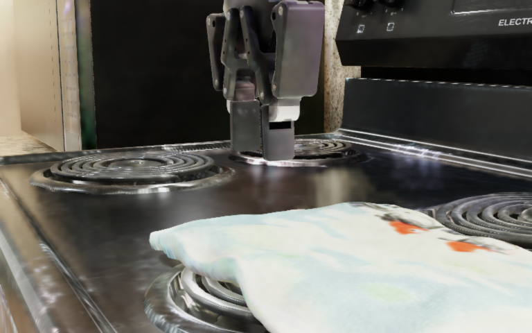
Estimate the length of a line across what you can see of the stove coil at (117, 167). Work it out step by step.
True size ≈ 17.7 cm
Opposite edges: (50, 170), (212, 165)
Size in pixels = √((212 - 50)² + (170 - 165)²) = 162 px
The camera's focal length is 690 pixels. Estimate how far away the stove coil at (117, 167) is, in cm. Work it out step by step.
Depth = focal length · true size / size in pixels = 690 · 17.7 / 162 = 75.4 cm
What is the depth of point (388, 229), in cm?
44.6
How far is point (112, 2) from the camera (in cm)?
108.0
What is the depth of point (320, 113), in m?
1.293
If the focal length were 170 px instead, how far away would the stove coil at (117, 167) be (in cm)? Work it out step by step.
Depth = focal length · true size / size in pixels = 170 · 17.7 / 162 = 18.6 cm
